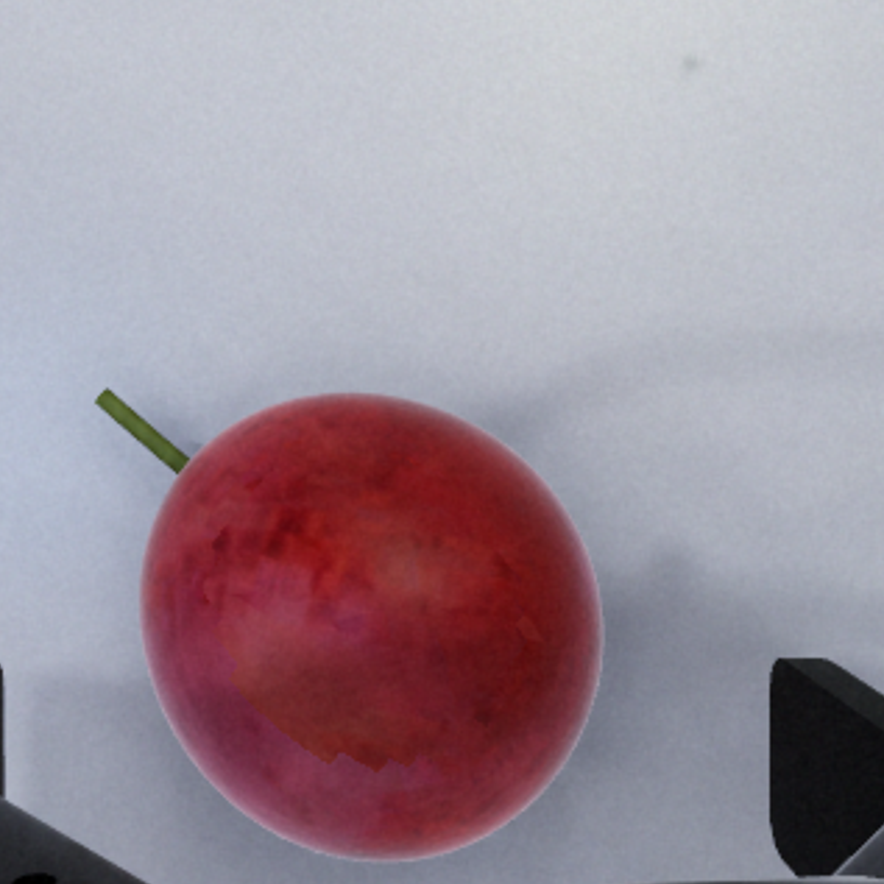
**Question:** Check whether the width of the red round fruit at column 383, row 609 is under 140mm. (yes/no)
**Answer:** Yes

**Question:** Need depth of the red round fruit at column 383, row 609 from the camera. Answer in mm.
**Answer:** About 151mm

